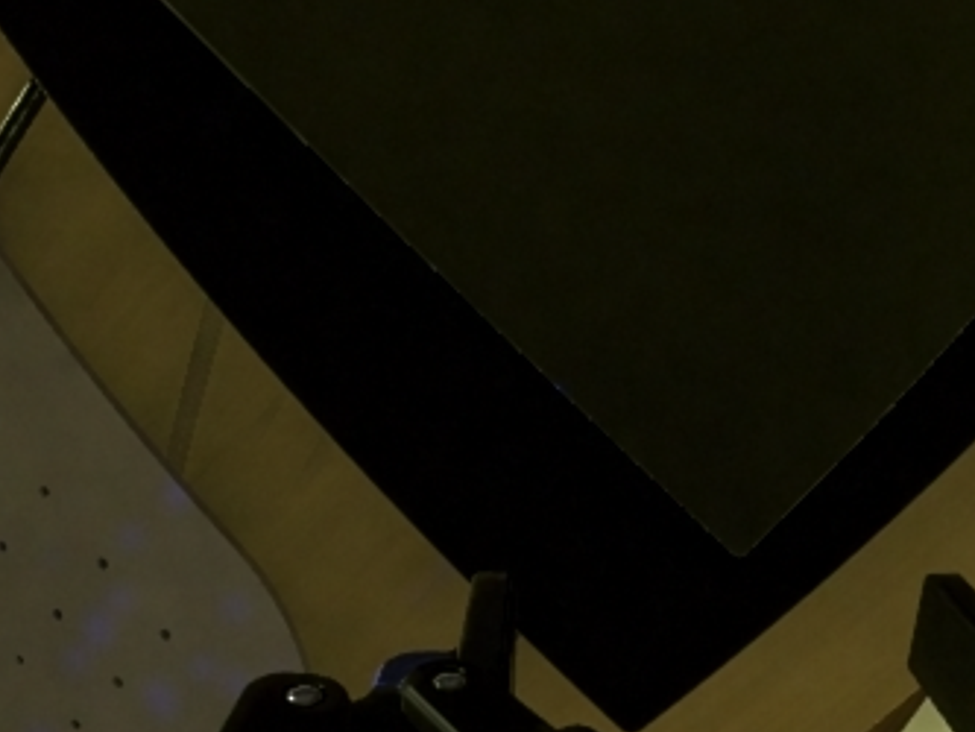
Lining my fingers up with the laptop @ <868, 33> takes a sideways move of 4 cm right.
In the end effector's frame, the laptop @ <868, 33>'s up/down displacement from the approach line is 12 cm up.
Moving straight along its axis, the tool tip reaches the level of the laptop @ <868, 33> after 3 cm.
The lateral and vertical move bringing the gripper in line with the spot at <666, 704> is 0 cm left and 5 cm down.
The spot at <666, 704> lies at roughly 22 cm from the camera.
